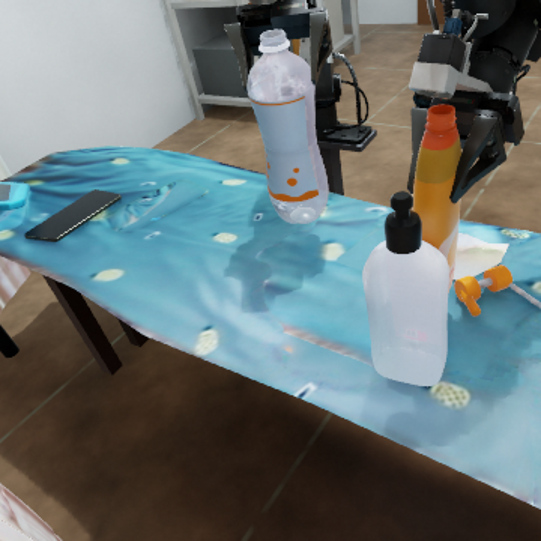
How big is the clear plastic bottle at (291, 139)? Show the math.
Physical size ~ 26.2 cm
Edges: (269, 30), (308, 222)
Size in pixels = sqrt((308 - 269)**2 + (222 - 30)**2) = 196 px
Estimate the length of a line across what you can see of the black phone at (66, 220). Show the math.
Physical size ~ 17.0 cm
Edges: (36, 240), (111, 192)
Size in pixels = sqrt((111 - 36)**2 + (240 - 192)**2) = 89 px
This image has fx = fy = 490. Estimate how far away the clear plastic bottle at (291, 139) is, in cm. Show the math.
Distance = focal length * physical size / size in pixels = 490 * 26.2 / 196 = 65.5 cm
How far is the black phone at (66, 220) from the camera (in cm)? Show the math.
Distance = focal length * physical size / size in pixels = 490 * 17.0 / 89 = 93.6 cm
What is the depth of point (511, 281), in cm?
62.1
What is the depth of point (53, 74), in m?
1.816
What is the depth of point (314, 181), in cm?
69.7
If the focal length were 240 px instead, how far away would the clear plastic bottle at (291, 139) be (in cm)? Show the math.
Distance = focal length * physical size / size in pixels = 240 * 26.2 / 196 = 32.1 cm
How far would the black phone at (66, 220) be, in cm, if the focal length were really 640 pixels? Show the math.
Distance = focal length * physical size / size in pixels = 640 * 17.0 / 89 = 122.2 cm
